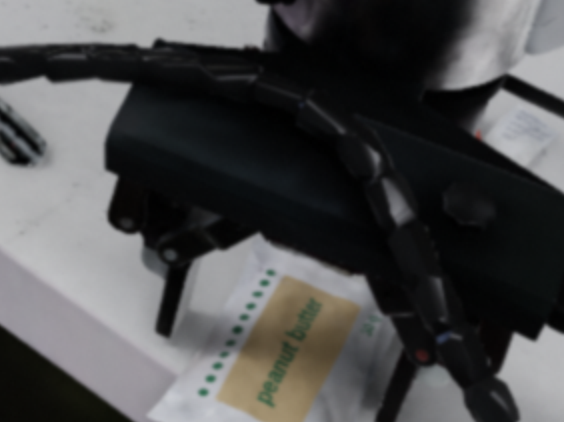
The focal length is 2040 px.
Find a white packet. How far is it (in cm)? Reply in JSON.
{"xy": [245, 405], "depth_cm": 72.4}
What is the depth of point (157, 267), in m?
0.732
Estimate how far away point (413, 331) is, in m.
0.697
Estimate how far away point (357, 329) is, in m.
0.764
